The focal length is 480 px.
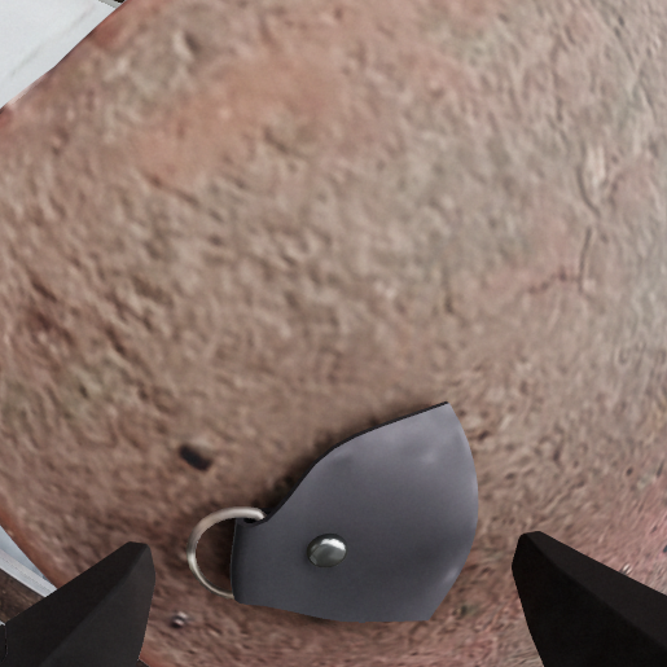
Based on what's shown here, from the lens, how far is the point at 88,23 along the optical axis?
11.4 cm

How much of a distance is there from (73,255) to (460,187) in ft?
0.24

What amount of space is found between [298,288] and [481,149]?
0.137 feet

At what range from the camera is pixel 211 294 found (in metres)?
0.08

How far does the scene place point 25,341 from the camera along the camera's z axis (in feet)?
0.27

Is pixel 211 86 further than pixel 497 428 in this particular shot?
No

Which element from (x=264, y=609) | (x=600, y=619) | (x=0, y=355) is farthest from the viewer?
(x=264, y=609)

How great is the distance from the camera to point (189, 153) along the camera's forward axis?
0.08 m

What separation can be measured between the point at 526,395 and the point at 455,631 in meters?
0.07

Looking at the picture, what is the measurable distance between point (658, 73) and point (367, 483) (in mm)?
108

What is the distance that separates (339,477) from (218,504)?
0.088 feet

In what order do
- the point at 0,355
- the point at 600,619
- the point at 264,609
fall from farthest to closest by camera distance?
1. the point at 264,609
2. the point at 0,355
3. the point at 600,619

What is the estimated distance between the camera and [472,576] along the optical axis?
106 millimetres

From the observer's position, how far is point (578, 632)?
0.06 m

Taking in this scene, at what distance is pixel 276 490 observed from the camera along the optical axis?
0.09 m

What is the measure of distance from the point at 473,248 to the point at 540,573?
6.2 centimetres

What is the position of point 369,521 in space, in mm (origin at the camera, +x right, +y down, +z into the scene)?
(8, 39, 94)

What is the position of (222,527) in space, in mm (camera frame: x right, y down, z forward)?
(-23, 42, 96)

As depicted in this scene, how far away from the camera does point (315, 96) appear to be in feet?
0.25

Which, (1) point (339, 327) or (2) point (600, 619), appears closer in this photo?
(2) point (600, 619)

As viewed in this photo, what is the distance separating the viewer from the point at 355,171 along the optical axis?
79mm

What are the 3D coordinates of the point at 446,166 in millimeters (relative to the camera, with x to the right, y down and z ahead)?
(21, -29, 80)

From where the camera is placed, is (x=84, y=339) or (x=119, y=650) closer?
(x=119, y=650)
